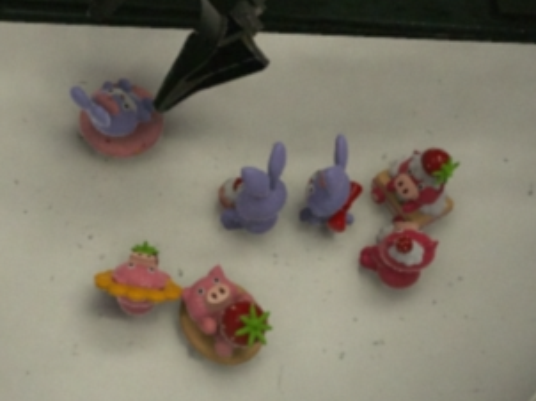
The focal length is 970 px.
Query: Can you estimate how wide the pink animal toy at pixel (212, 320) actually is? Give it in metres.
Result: 0.065 metres, roughly.
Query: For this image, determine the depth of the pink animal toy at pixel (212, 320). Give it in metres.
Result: Its depth is about 0.634 metres.
